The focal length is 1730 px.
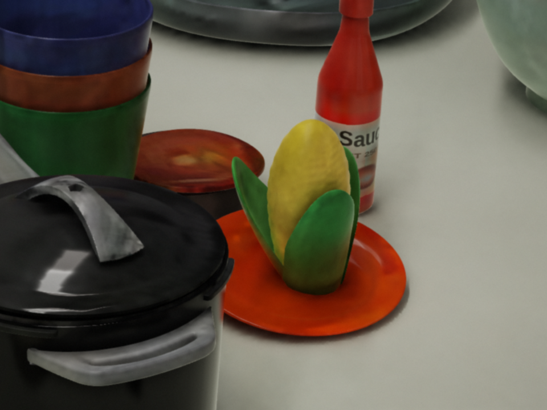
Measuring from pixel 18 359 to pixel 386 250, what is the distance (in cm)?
25.0

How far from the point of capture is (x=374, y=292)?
77.7cm

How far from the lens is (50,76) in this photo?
740mm

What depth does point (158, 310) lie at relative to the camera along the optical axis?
1.973 feet

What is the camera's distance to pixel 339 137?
0.830 m

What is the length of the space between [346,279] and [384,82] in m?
0.238

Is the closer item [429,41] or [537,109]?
[537,109]

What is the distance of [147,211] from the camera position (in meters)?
0.651

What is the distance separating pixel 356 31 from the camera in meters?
0.816

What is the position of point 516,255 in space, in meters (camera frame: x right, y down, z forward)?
(0.116, 0.024, 0.824)

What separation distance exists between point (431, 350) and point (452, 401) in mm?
39

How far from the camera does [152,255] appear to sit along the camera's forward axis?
2.043 ft

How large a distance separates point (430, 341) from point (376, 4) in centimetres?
39.9

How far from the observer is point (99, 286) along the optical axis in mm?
605

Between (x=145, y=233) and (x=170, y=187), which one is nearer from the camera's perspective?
(x=145, y=233)

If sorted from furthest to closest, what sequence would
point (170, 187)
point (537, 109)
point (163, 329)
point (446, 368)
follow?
point (537, 109)
point (170, 187)
point (446, 368)
point (163, 329)

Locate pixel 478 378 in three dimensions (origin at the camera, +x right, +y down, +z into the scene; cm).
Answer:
(8.6, 7.3, 72.8)
